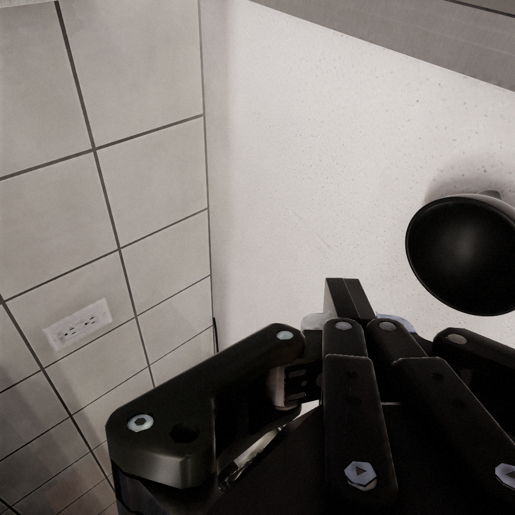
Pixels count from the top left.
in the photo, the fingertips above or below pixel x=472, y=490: above
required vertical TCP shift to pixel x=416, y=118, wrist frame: 6cm up
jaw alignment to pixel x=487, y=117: 16cm right, then 6cm up
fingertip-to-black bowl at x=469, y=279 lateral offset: 18cm right
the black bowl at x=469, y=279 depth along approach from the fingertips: 25cm
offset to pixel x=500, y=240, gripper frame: 19cm right, then 5cm down, then 24cm forward
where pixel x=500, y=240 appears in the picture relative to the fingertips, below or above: above
